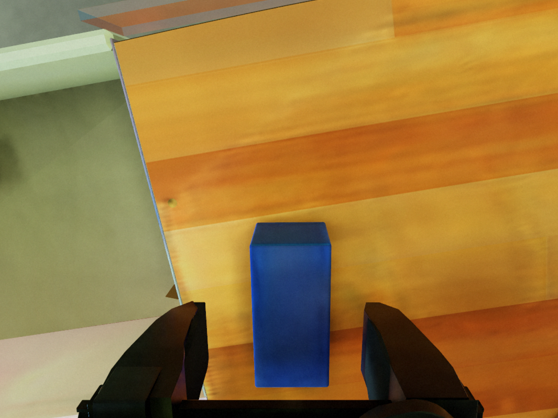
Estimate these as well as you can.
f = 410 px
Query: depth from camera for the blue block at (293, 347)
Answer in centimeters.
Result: 15.5 cm.
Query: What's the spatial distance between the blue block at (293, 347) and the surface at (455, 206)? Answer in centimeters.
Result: 8.9 cm.
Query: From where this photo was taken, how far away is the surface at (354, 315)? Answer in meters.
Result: 0.184 m.
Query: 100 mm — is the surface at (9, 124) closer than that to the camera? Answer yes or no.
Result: No.
